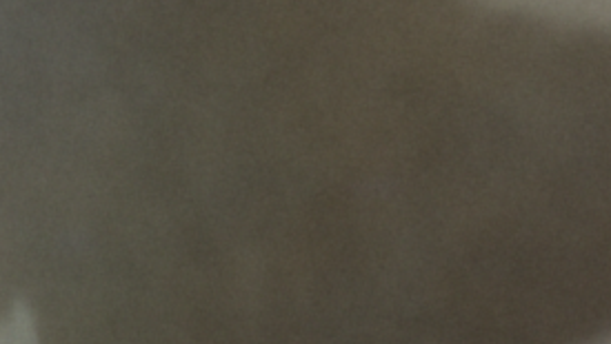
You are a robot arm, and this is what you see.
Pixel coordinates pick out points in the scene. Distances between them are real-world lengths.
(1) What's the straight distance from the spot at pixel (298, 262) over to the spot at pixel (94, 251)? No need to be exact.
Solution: 1 inch
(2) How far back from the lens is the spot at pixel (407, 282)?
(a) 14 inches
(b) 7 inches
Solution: b
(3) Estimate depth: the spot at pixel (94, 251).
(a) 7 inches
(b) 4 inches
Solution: a
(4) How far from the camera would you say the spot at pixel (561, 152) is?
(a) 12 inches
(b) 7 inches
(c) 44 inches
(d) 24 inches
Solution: b
